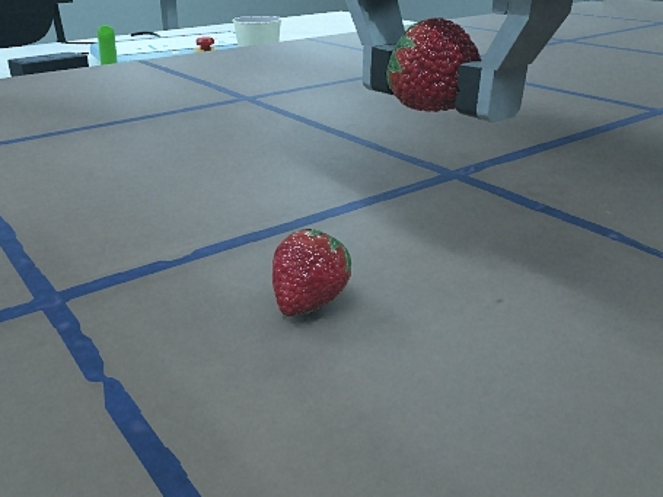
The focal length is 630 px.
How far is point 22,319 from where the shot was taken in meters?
0.242

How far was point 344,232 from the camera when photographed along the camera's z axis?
319mm

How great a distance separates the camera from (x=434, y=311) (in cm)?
25.6

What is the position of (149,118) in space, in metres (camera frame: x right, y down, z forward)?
(-0.148, -0.105, 0.501)

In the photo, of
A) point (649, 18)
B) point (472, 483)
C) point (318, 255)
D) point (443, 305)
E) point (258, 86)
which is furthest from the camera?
point (649, 18)

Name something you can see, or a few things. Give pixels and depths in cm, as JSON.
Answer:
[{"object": "green cylinders", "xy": [107, 35], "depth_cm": 87.6}, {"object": "red strawberry", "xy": [421, 83], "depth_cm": 22.8}]

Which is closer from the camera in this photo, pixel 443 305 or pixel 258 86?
pixel 443 305

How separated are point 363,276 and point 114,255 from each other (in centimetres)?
11.8

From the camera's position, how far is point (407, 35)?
0.755ft

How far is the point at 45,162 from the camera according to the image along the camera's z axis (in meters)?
0.406

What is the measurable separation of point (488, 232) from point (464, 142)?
0.148 meters

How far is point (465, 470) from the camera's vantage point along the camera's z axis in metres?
0.182

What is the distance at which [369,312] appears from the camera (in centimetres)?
25.4

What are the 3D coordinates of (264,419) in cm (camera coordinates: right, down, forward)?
(-2.1, 5.4, 19.7)

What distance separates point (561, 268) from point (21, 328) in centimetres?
23.1

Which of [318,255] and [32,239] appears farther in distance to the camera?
[32,239]

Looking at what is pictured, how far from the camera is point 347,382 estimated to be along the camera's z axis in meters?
0.214

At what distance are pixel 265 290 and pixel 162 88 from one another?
396mm
